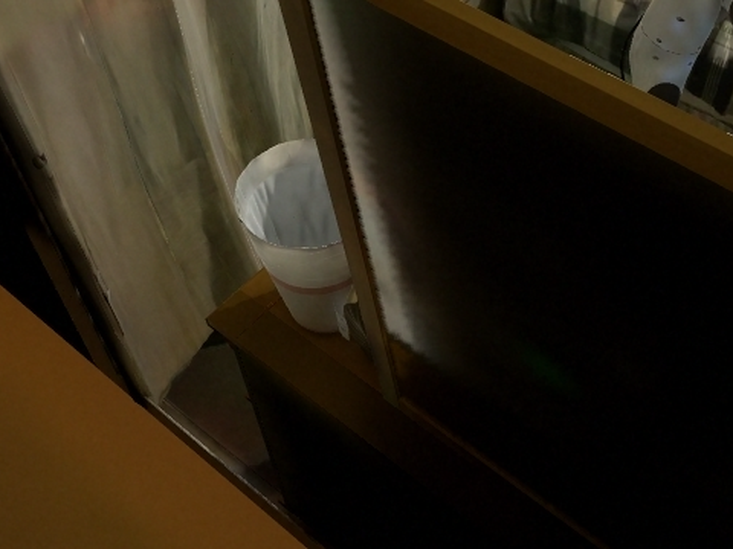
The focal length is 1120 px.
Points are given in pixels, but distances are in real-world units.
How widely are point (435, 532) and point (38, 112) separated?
1.132 m

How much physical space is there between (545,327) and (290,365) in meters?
0.820

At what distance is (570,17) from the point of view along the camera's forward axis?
3.163m

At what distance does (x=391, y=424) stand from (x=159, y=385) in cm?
120.2

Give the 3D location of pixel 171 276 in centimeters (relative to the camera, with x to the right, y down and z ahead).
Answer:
(-49.8, 0.6, 286.4)

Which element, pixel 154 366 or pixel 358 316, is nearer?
pixel 358 316

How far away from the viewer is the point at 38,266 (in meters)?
3.460

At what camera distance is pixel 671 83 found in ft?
6.102

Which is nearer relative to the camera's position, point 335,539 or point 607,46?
point 335,539

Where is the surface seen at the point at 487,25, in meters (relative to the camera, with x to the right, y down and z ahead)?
(0.111, -0.229, 1.033)

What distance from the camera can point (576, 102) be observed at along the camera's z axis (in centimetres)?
100.8

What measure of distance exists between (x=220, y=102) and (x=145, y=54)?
1.261ft

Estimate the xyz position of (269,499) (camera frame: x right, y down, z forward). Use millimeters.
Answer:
(-252, 585, 2913)

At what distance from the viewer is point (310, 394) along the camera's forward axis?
2.074m

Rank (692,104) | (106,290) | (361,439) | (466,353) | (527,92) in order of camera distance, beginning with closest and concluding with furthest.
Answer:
(527,92), (466,353), (361,439), (106,290), (692,104)

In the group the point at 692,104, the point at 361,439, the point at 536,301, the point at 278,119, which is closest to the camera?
the point at 536,301

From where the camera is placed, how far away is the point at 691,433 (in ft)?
4.326

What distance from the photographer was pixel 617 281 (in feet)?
3.908

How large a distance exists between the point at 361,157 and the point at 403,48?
0.275 meters

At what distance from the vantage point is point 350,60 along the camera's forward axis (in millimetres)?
1260

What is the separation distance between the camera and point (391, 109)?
1273 mm

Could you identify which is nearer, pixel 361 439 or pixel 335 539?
pixel 361 439

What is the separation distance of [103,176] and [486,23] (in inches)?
63.09
